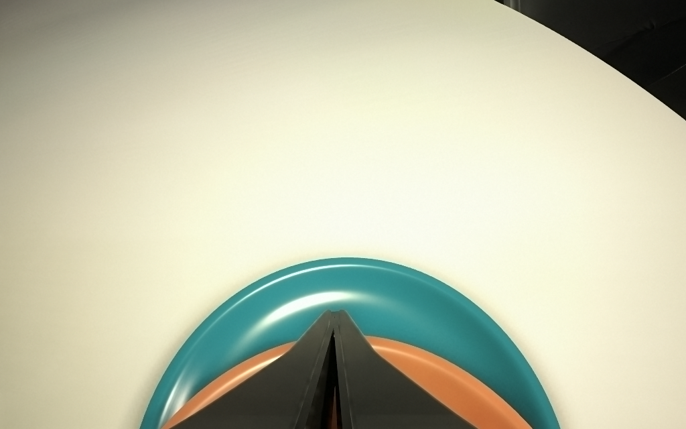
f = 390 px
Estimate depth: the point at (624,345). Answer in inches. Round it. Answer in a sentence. The point at (624,345) appears at a camera distance of 5 inches.
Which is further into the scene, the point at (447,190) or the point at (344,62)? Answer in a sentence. Between the point at (447,190) and the point at (344,62), the one lying at greater depth is the point at (344,62).
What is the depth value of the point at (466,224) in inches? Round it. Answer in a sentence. The estimated depth of the point at (466,224) from the camera is 6 inches.
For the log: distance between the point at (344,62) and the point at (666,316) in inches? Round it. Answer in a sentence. The point at (344,62) and the point at (666,316) are 7 inches apart.
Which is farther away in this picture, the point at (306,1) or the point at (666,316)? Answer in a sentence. Between the point at (666,316) and the point at (306,1), the one that lies farther from the camera is the point at (306,1).
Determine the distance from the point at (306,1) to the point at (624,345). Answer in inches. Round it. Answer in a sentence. As the crow flies, the point at (306,1) to the point at (624,345) is 11 inches.
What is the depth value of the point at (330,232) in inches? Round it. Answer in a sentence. Measured from the camera, the point at (330,232) is 6 inches away.
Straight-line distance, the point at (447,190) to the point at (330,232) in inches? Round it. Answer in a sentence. The point at (447,190) and the point at (330,232) sit about 2 inches from each other.
